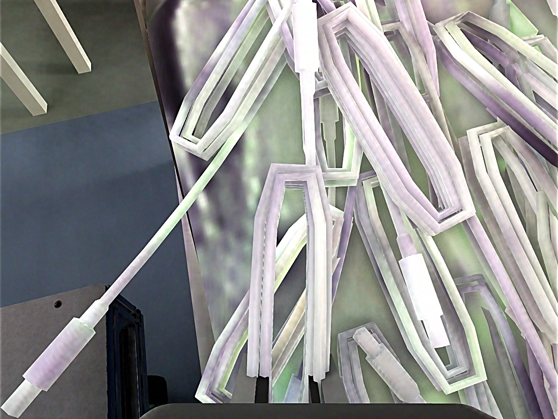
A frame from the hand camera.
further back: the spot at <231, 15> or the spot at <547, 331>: The spot at <231, 15>.
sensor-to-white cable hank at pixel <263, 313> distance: 100mm.
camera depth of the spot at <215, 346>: 122mm.
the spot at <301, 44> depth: 112mm.
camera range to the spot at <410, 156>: 144mm.
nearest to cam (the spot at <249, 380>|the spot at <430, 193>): The spot at <249, 380>.
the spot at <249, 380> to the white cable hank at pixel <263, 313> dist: 16mm.
